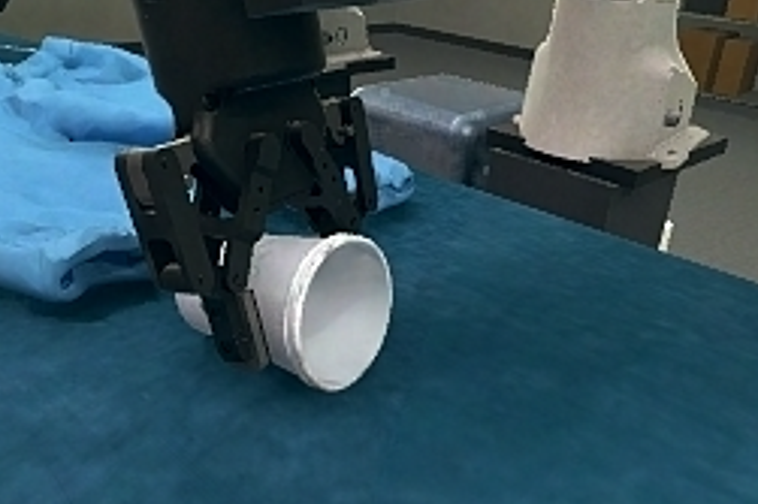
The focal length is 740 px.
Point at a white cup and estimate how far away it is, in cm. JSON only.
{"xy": [333, 300], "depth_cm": 38.8}
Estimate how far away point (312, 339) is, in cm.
38.5
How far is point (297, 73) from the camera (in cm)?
29.9
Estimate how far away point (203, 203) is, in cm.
32.4
